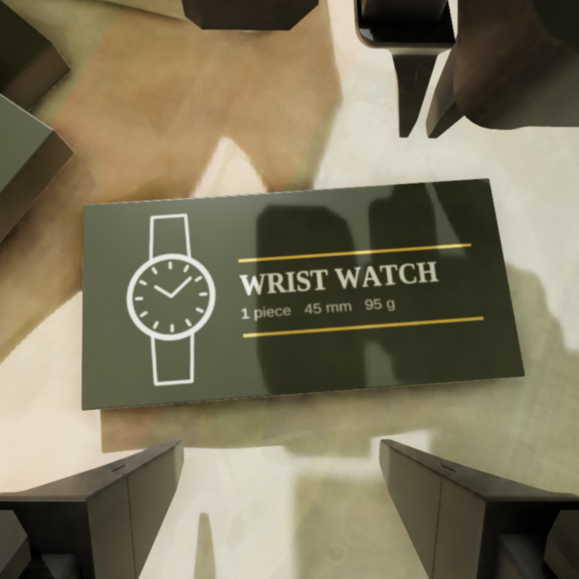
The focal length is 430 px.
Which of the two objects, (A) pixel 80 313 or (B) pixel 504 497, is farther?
(A) pixel 80 313

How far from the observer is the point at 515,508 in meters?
0.10

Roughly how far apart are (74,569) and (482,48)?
0.15m

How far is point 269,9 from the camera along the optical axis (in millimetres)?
122

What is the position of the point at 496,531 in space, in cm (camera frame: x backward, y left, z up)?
(-10.4, -5.0, -5.8)

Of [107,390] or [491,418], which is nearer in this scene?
[107,390]

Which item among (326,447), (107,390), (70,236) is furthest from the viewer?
(70,236)

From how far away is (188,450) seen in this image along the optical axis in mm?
201

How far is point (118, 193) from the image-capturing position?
0.24 metres

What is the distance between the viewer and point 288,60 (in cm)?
24.3

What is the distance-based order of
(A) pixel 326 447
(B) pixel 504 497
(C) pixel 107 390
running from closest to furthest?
(B) pixel 504 497
(C) pixel 107 390
(A) pixel 326 447

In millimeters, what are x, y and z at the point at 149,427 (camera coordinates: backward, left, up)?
(-203, 67, -66)

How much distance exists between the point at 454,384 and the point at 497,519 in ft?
0.38

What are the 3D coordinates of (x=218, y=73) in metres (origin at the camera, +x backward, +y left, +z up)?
(-0.241, 0.040, 0.120)

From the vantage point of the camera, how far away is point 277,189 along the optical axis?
23.5 centimetres

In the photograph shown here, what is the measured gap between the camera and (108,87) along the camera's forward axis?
0.790ft

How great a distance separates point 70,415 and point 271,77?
8.11 inches

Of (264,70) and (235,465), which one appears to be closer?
(235,465)

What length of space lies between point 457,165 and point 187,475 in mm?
211

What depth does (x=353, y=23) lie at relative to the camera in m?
0.25

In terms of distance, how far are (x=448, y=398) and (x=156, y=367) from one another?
140 mm

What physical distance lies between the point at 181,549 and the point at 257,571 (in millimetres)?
36

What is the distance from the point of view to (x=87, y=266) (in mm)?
198
